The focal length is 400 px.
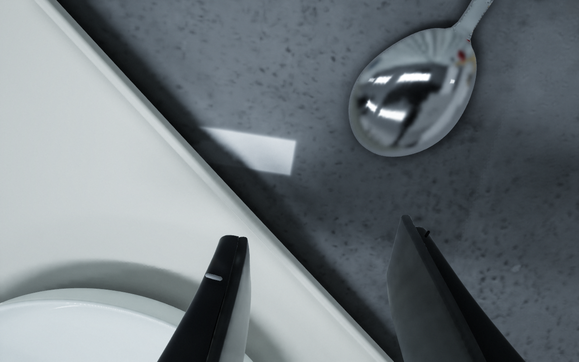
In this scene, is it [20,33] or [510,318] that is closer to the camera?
[20,33]

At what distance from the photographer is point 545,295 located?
0.169 m

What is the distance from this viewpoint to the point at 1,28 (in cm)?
13.9

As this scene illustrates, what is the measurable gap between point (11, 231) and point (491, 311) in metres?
0.208

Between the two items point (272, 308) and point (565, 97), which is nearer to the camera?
point (565, 97)

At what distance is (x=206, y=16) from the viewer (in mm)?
138

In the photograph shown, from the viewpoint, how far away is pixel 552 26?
0.442ft

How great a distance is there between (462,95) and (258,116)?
71mm

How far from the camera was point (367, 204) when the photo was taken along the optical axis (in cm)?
15.9

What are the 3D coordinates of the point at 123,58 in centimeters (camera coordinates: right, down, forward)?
(-6.0, -4.5, 14.3)

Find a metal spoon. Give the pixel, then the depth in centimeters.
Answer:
[440,68], 12.3 centimeters

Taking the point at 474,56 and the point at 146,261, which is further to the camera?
the point at 146,261

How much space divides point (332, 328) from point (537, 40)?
0.452ft

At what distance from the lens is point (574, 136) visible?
0.482 feet

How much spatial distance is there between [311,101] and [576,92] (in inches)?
3.73

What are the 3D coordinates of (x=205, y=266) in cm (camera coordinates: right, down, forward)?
(-3.6, 3.6, 16.8)

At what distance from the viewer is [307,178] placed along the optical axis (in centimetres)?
15.6

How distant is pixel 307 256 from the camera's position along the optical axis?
0.549ft
